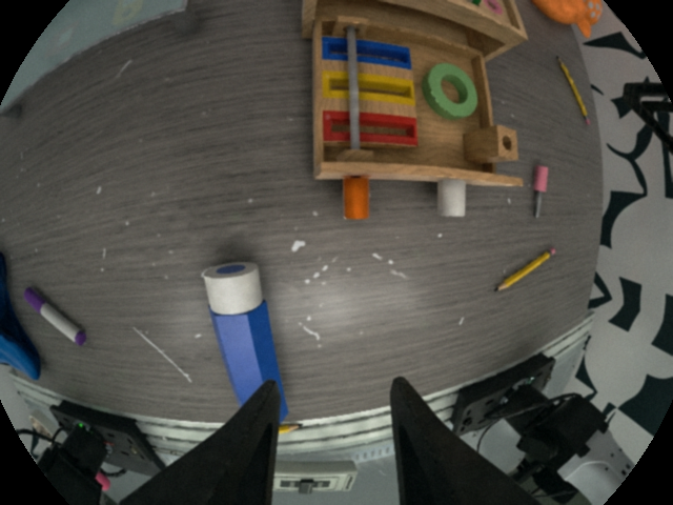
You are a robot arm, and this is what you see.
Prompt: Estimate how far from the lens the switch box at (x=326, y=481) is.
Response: The estimated depth of the switch box at (x=326, y=481) from the camera is 22.9 cm.

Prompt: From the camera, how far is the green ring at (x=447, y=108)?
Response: Looking through the camera, the green ring at (x=447, y=108) is about 16.3 cm away.

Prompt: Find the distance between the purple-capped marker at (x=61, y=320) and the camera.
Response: The distance between the lens and the purple-capped marker at (x=61, y=320) is 15.1 cm.

